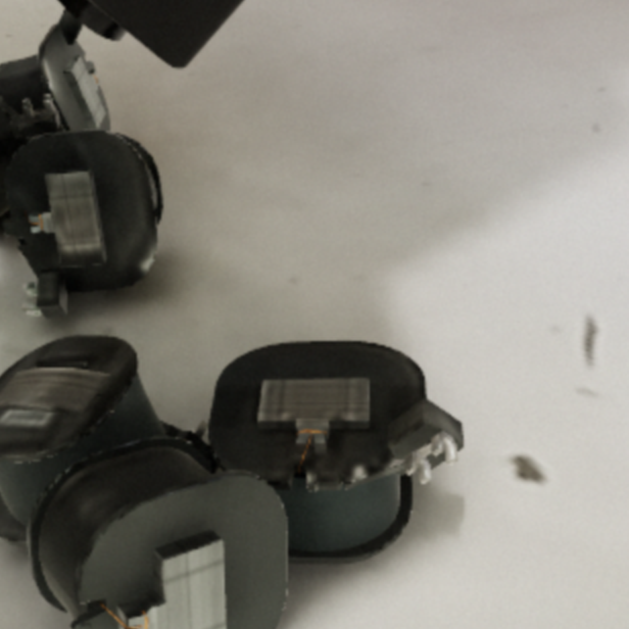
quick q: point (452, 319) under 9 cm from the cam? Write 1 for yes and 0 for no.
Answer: 0
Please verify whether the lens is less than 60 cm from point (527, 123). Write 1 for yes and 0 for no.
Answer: 1
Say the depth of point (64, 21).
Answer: About 25.1 cm.
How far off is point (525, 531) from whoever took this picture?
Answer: About 15.4 cm.
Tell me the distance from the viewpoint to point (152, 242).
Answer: About 20.4 cm.
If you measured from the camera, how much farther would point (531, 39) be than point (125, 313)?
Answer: About 9.8 cm.
